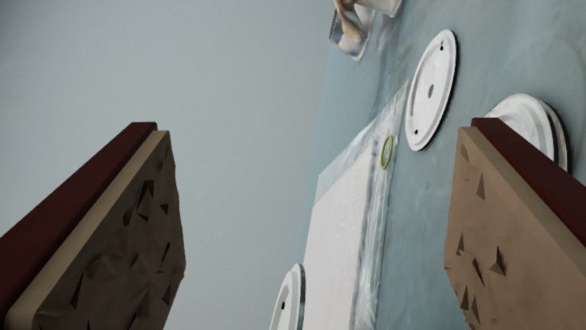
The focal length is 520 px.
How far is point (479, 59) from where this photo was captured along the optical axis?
321 millimetres

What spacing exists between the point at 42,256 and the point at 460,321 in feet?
0.872

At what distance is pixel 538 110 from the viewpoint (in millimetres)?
223

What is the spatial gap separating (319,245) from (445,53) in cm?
41.1

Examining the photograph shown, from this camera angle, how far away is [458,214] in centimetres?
6.8

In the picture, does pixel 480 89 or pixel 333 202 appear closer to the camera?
pixel 480 89

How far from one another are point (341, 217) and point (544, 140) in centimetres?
40.8

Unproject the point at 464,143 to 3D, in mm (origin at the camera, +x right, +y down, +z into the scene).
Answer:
(22, -3, 66)

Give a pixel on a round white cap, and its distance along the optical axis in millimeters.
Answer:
(425, 114), 398 millimeters

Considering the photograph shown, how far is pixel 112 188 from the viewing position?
5.3 cm

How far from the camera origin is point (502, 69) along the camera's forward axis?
287 mm

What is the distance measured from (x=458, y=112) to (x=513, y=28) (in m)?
0.068

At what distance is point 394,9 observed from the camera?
1.888 ft

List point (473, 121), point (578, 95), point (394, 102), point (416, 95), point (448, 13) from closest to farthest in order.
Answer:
point (473, 121) → point (578, 95) → point (448, 13) → point (416, 95) → point (394, 102)

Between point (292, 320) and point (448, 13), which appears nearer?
point (292, 320)

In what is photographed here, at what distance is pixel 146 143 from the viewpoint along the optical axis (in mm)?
65

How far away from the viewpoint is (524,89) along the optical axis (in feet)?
0.844

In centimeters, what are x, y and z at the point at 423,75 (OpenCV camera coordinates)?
(10.7, -7.3, 42.4)
